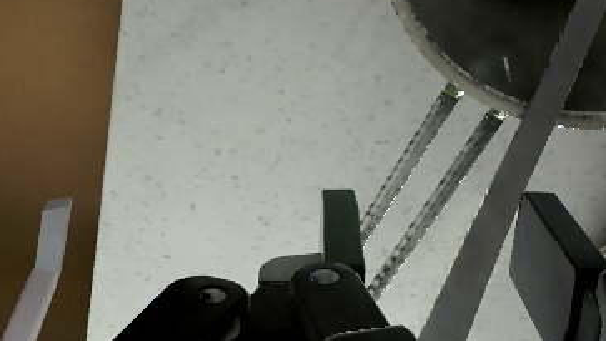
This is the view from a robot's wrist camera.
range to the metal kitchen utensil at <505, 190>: 30cm
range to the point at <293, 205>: 47cm
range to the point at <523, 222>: 17cm
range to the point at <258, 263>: 51cm
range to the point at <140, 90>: 43cm
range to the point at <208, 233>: 49cm
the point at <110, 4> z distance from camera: 142cm
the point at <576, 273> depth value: 13cm
